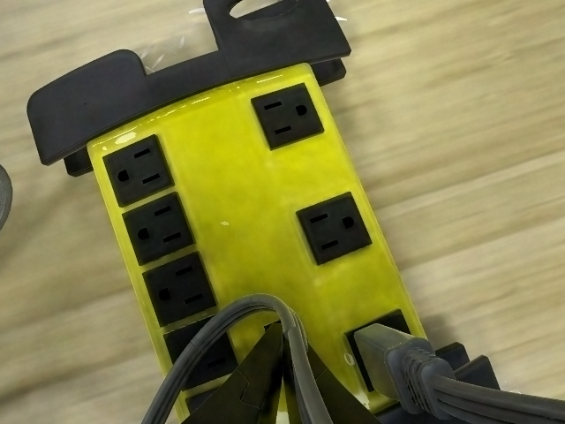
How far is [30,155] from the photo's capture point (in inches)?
8.55

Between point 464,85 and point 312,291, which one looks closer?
point 312,291

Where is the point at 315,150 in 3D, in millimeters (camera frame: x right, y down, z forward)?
(16, -29, 178)

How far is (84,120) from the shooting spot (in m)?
0.180

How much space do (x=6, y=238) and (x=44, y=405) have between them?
0.092 meters

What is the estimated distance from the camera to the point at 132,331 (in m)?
0.204

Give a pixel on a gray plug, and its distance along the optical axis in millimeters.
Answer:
[399,371], 125 millimeters

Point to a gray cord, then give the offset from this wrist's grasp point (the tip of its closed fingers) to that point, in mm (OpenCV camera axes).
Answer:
(309, 412), offset (5, -4, -69)

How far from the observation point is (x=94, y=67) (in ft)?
0.593

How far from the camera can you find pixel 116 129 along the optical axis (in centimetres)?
18.0

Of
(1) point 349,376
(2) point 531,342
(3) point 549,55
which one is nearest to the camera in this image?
(1) point 349,376

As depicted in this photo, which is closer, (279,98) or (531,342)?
(279,98)

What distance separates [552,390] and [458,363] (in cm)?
5.4

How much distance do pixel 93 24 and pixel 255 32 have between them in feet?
0.369

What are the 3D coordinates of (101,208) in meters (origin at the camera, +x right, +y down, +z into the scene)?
(-0.101, -0.002, 0.213)

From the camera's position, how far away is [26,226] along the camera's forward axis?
0.695 ft

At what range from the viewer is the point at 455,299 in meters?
0.205

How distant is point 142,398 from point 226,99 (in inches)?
6.29

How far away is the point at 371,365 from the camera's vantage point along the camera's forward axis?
5.85 inches
